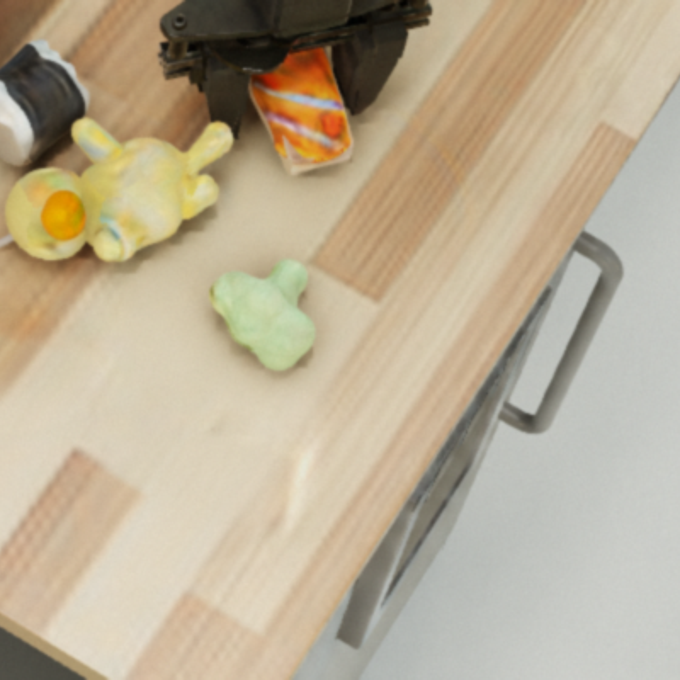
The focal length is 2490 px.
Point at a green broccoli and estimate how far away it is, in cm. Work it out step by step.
Location: (272, 318)
Edges: (256, 277), (279, 370)
Size in the image = sqrt((279 - 256)^2 + (370 - 277)^2) = 96 px
Real size: about 3.4 cm
Distance from the camera = focal length * real size / size in the image = 2490 * 3.4 / 96 = 88.2 cm
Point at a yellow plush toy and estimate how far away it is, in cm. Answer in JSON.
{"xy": [148, 175], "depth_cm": 86.9}
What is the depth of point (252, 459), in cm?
85.9
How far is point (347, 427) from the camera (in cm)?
86.8
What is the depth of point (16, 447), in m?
0.852
